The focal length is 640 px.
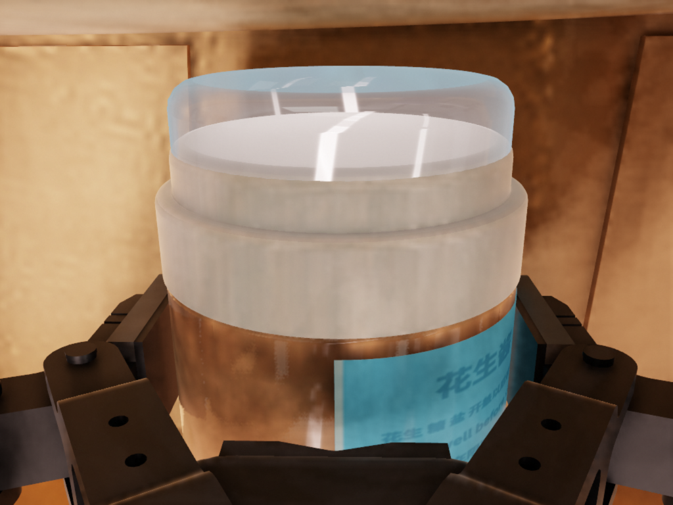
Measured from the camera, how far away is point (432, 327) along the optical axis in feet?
0.339

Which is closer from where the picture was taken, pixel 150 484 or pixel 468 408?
pixel 150 484

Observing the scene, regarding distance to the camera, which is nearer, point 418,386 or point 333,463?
point 333,463

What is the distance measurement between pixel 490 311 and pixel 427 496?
0.043 m

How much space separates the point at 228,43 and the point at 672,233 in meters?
0.131

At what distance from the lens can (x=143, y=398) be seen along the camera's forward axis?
3.42 inches

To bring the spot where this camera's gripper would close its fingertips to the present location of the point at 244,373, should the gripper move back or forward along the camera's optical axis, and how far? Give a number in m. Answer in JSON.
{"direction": "back", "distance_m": 0.046}

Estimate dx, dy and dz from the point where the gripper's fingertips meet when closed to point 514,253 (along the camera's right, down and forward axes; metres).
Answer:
(0.030, -0.014, -0.041)

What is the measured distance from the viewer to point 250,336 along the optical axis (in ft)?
0.344

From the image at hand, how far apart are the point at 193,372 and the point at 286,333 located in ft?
0.086

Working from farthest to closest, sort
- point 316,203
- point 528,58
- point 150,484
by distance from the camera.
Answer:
point 528,58, point 316,203, point 150,484

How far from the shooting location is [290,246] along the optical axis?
96 mm

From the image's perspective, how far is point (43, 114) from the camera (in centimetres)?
17.0

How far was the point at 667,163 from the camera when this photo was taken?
17.2 cm

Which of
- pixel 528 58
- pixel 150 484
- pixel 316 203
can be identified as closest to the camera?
pixel 150 484

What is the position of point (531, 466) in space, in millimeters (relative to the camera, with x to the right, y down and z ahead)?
(23, 25, 75)

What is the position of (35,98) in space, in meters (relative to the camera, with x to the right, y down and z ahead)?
(-0.079, -0.040, 0.169)

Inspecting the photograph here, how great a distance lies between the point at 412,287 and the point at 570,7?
2.09 inches

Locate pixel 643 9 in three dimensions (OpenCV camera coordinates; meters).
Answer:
(0.055, -0.044, 0.116)

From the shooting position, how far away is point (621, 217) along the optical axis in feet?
0.581

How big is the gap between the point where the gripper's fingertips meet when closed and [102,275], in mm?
76

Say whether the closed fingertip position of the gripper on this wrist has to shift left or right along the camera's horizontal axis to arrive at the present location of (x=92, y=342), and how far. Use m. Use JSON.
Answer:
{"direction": "left", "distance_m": 0.044}

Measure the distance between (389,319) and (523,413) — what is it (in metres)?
0.026

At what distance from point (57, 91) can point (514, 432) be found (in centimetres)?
14.5

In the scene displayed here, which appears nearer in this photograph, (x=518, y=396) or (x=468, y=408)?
(x=518, y=396)

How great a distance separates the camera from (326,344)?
0.102m

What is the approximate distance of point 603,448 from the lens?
8.1cm
